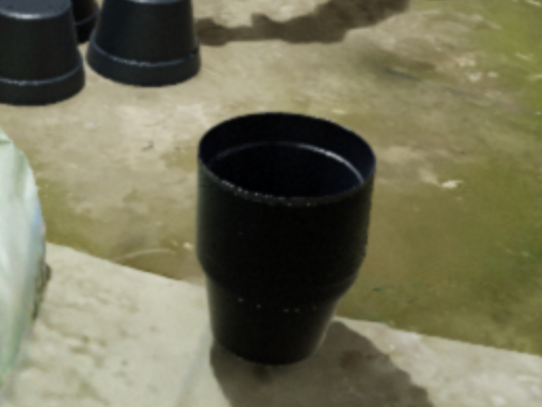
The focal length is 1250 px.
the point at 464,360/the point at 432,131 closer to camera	point at 464,360
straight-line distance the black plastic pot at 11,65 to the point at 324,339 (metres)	0.78
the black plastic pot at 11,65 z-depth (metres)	2.13
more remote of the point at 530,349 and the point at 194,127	point at 194,127
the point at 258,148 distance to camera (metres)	1.68
